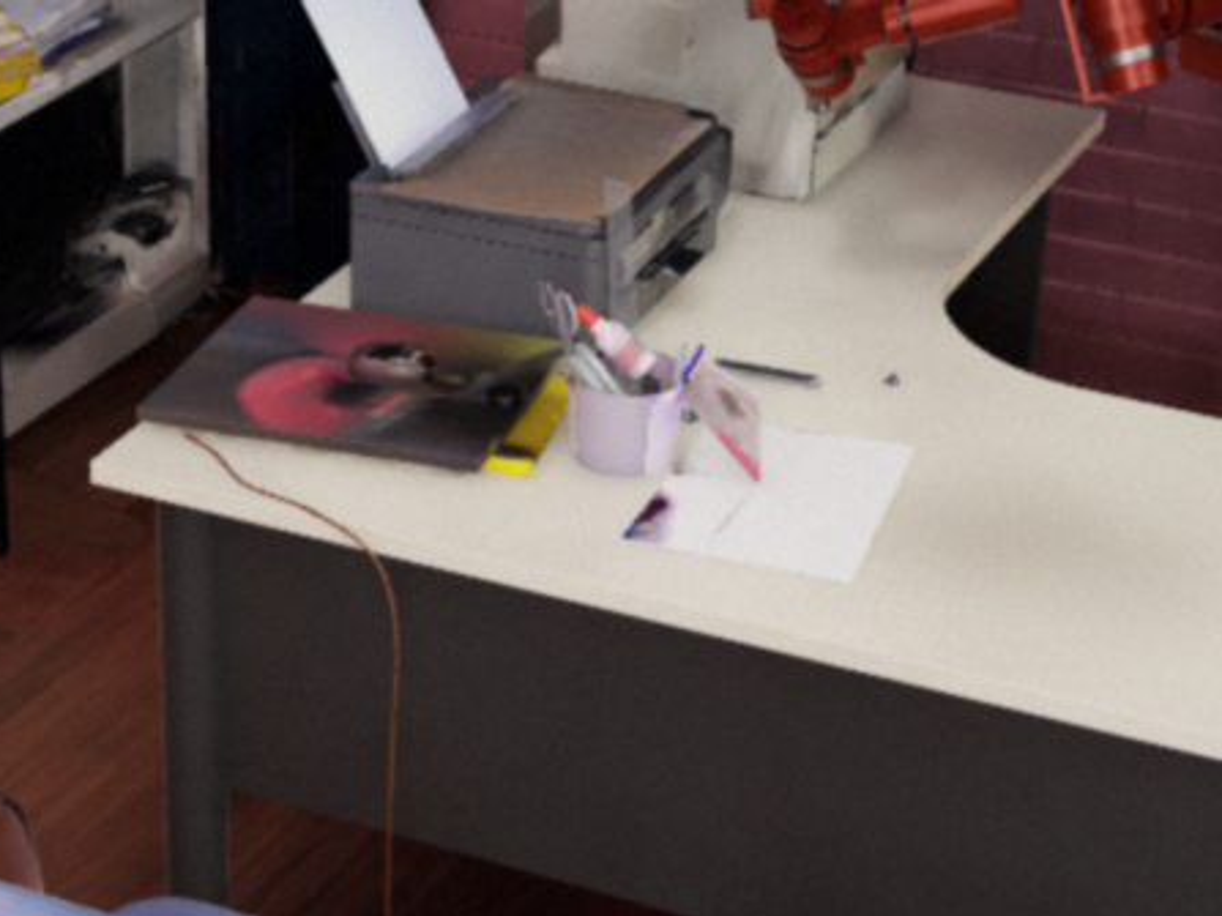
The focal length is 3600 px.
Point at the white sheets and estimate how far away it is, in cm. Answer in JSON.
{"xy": [821, 520], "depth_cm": 356.7}
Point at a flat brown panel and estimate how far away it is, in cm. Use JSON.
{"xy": [542, 143], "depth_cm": 401.8}
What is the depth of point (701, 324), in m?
3.983
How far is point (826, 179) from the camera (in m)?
4.325
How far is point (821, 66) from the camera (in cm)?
384.8
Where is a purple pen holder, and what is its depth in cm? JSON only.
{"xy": [613, 425], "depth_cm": 362.3}
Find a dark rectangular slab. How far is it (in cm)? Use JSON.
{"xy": [282, 362], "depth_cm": 384.1}
